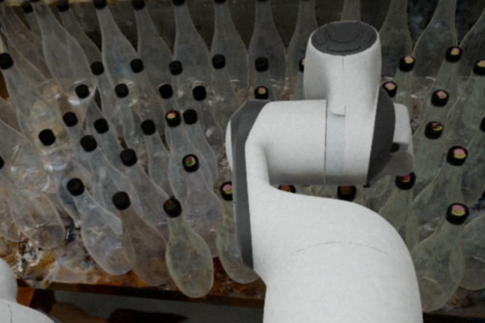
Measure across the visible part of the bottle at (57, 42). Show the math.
True size ≈ 7.3 cm
Edge pixels: (43, 50), (71, 36)
Size in pixels = √((71 - 43)² + (50 - 36)²) = 31 px
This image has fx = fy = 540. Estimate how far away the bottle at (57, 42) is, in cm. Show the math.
Distance from the camera = focal length × true size / size in pixels = 540 × 7.3 / 31 = 127.2 cm
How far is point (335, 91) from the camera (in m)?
0.575
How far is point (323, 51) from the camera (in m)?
0.580
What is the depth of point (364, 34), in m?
0.579
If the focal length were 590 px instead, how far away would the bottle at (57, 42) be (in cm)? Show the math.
Distance from the camera = focal length × true size / size in pixels = 590 × 7.3 / 31 = 138.9 cm
